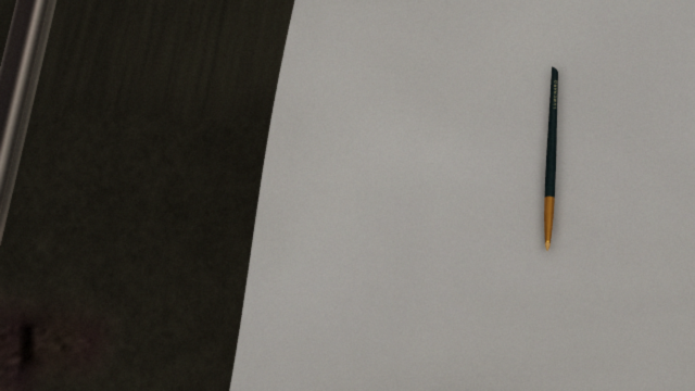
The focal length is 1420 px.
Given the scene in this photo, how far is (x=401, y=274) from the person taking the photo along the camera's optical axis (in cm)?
104.6

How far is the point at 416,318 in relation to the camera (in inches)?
40.59

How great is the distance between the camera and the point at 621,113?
1.06m

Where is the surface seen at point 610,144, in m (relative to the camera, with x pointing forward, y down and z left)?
(1.056, -0.038, -0.196)

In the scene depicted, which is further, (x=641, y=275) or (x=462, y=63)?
(x=462, y=63)

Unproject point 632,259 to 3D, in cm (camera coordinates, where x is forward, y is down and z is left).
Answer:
(101.9, 4.6, -20.5)

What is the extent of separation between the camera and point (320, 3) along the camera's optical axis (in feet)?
3.77

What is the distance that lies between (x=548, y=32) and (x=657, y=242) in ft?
0.63

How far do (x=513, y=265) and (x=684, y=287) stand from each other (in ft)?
0.40

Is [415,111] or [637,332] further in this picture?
[415,111]

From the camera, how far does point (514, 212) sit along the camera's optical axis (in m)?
1.05

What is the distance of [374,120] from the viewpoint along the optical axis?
110.0 centimetres

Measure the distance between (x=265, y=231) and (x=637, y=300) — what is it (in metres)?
0.28

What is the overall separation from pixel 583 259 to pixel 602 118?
0.371 ft

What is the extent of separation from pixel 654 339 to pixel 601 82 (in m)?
0.21

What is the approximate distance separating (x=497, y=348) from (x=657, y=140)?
0.20m

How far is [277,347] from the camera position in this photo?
1.04m

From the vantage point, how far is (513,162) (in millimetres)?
1065

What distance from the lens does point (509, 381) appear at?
3.281 feet

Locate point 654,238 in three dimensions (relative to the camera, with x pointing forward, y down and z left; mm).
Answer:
(1022, 31, -221)

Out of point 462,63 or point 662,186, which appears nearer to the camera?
point 662,186
